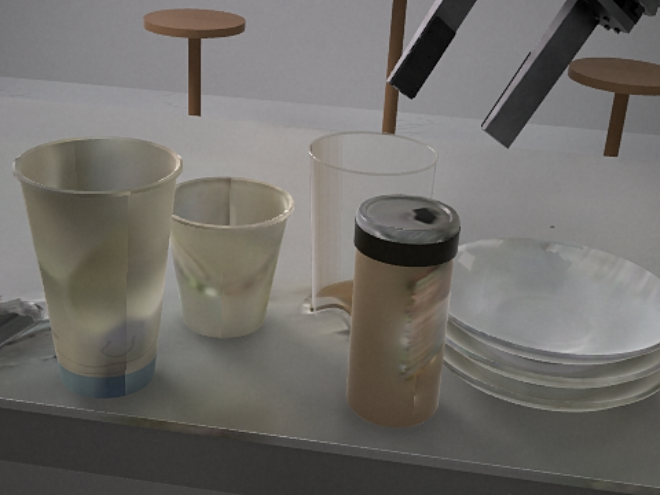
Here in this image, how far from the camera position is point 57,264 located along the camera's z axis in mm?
528

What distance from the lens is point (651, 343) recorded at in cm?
56.4

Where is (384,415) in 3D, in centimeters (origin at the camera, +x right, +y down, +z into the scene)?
(3.1, 9.6, 55.4)

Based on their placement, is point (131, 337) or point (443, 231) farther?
point (131, 337)

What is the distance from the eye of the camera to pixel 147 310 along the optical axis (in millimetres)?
557

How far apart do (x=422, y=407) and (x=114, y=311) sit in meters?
0.183

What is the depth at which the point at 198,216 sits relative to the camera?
669 millimetres

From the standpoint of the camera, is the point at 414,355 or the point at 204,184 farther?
the point at 204,184

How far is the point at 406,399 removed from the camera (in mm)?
549

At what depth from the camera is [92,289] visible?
53.1cm

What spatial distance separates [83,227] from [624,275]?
0.353 metres

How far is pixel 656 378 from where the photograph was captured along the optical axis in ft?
1.909

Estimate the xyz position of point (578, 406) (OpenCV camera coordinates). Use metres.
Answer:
(0.139, 0.089, 0.545)

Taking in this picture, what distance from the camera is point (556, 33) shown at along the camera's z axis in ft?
1.801

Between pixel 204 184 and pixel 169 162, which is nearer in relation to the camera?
pixel 169 162

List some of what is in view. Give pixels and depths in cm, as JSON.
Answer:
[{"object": "short white paper cup", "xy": [230, 216], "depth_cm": 67.6}, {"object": "beige cylindrical container", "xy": [396, 327], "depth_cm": 53.0}, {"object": "round white dish", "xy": [593, 321], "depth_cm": 61.6}, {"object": "tall white paper cup", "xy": [128, 190], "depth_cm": 50.5}]

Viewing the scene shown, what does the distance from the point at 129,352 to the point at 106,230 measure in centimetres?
8.4

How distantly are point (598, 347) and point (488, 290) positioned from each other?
8.7 centimetres
